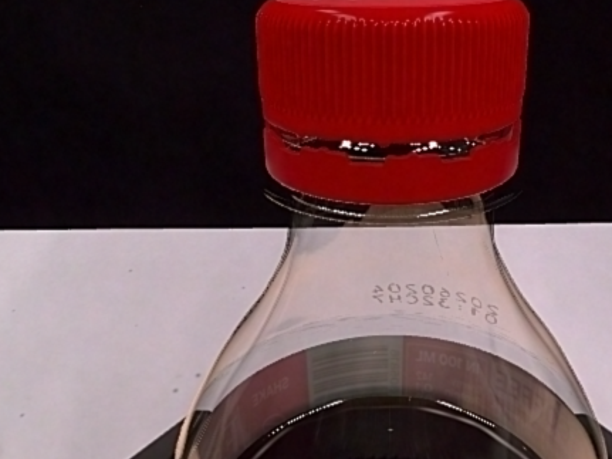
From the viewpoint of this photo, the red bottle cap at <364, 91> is 6cm away.
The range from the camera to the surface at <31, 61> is 112cm.
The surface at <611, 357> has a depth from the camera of 24cm.
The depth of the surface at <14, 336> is 28cm.
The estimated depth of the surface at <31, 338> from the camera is 27cm.
